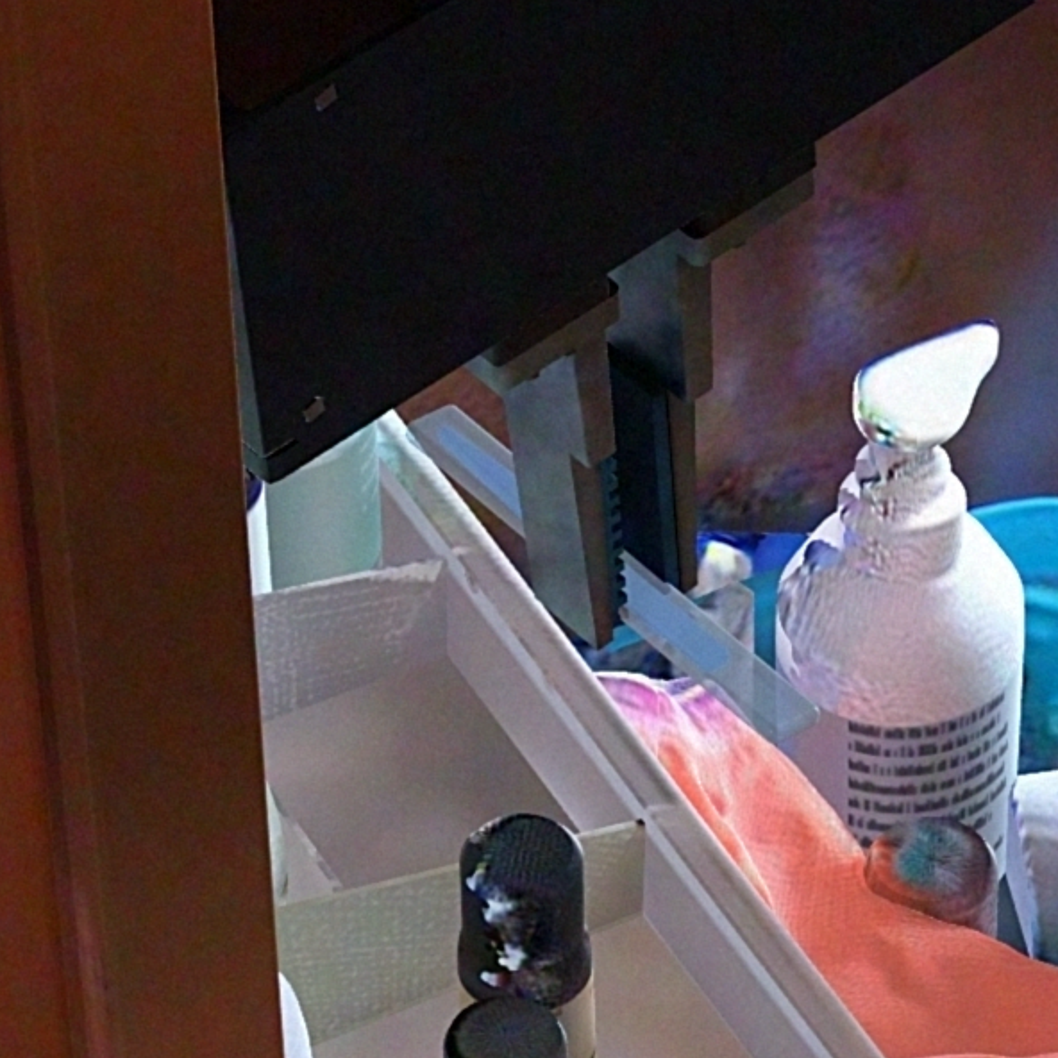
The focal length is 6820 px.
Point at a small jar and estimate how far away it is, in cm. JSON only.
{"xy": [951, 851], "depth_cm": 135.1}
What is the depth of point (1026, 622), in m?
1.452
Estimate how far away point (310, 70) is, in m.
0.995
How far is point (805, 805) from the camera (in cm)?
136.2
